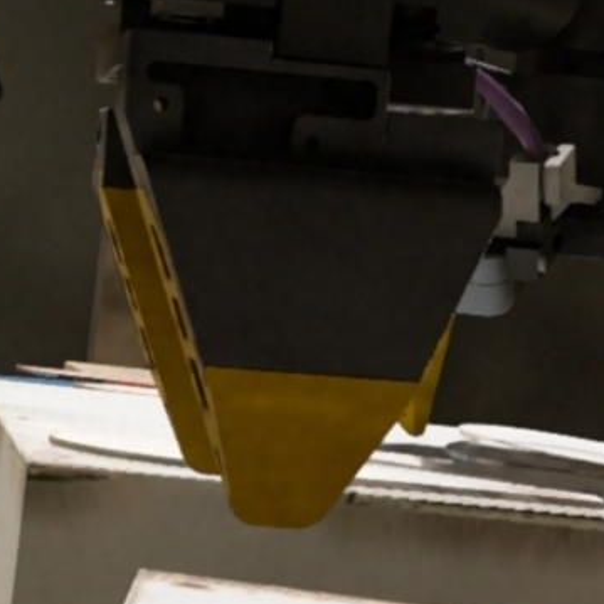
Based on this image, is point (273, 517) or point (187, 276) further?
point (273, 517)

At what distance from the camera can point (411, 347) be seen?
388 millimetres

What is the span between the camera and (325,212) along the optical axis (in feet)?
1.26

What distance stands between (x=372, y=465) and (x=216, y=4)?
1.419 feet

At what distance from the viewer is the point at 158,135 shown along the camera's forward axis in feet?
1.26

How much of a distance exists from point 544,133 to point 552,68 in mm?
27

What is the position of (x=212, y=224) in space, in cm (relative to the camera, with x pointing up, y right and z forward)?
(1.3, -1.4, 38.1)

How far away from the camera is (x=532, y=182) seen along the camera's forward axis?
80.6cm

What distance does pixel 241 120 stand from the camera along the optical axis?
0.39 m

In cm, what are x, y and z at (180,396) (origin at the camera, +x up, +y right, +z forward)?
(-1.9, -2.5, 47.8)

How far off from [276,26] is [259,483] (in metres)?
0.08

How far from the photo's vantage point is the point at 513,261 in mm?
813

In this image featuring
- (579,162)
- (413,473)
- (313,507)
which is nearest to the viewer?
(313,507)

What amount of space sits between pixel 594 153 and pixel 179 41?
1.682ft

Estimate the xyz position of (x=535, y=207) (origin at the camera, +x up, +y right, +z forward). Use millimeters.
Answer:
(32, 80, 809)

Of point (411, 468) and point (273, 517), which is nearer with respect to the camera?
point (273, 517)

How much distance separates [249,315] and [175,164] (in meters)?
0.03

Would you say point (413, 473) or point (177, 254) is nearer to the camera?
point (177, 254)

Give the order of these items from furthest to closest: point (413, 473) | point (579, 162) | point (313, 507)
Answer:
point (579, 162), point (413, 473), point (313, 507)

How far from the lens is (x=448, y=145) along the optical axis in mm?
391

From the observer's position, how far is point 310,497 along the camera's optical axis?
403 mm

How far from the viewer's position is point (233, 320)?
1.255 ft

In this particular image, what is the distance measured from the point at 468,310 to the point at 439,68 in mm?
395
